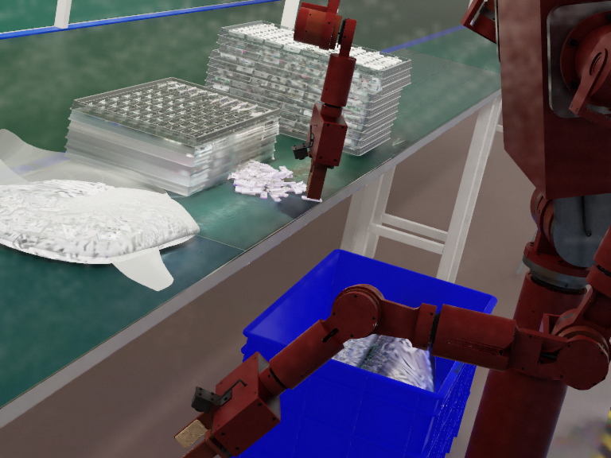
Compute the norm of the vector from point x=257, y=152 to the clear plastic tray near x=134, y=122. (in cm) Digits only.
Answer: 32
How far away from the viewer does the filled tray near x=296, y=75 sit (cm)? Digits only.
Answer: 251
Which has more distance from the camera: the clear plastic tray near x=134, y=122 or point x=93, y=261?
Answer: clear plastic tray near x=134, y=122
